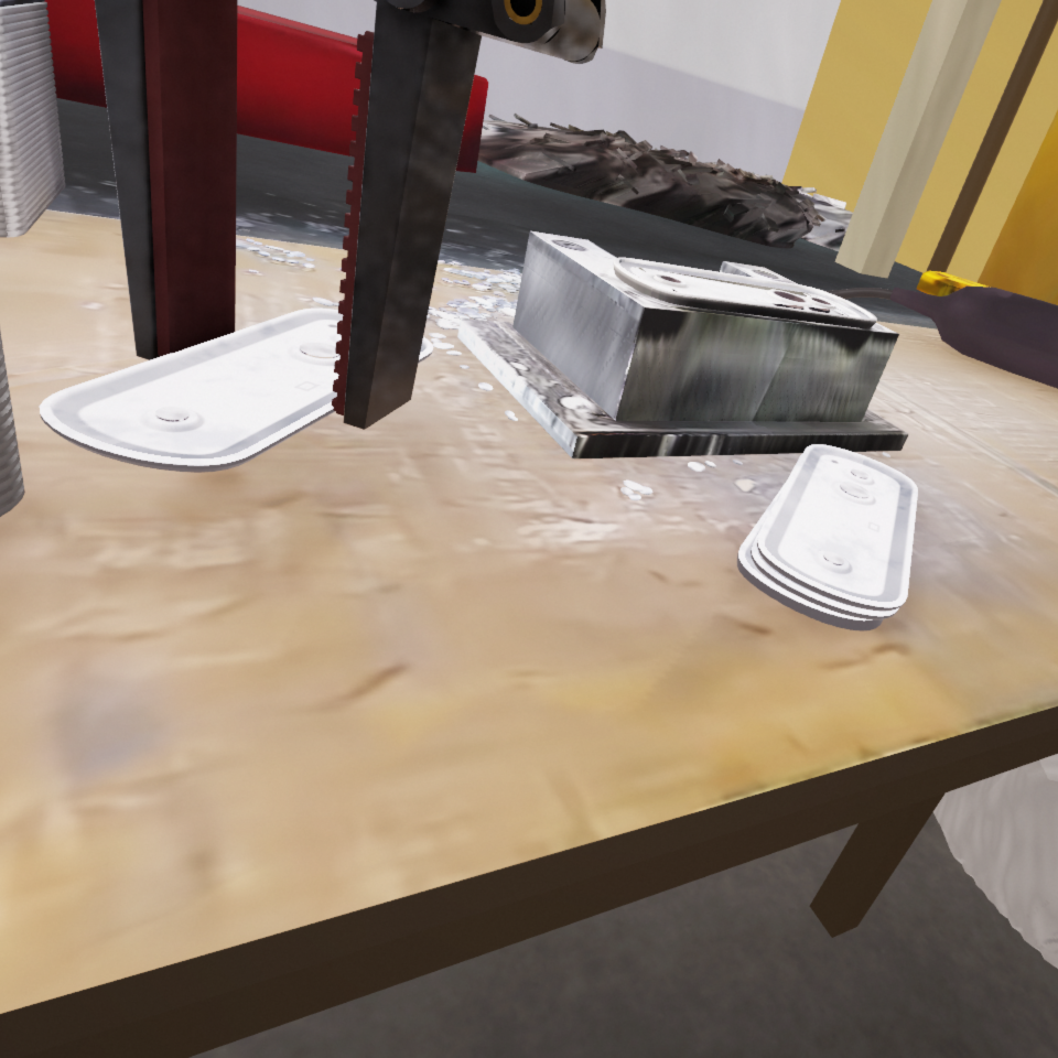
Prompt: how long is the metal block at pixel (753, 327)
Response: 15.0 centimetres.

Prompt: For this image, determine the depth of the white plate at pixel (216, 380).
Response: 15.9 centimetres.

